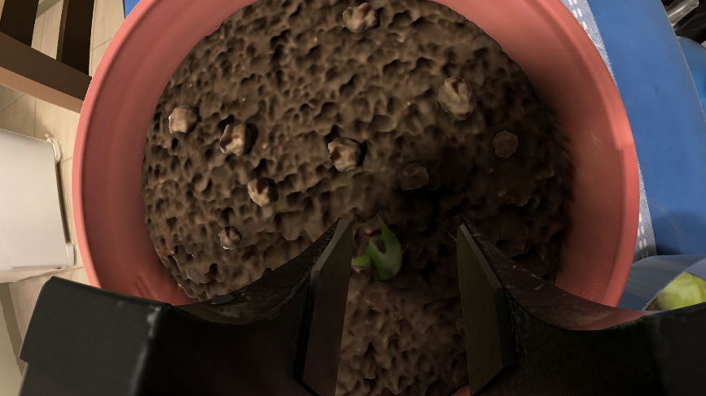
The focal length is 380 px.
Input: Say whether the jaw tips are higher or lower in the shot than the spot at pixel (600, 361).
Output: higher
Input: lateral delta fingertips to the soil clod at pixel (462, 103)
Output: right: 1.3 inches
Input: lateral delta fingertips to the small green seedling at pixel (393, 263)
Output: left: 0.2 inches
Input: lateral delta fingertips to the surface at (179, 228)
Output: left: 5.6 inches
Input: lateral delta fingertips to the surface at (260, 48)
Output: left: 3.5 inches
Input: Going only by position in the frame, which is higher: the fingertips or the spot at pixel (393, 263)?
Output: the fingertips
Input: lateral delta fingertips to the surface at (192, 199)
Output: left: 5.2 inches
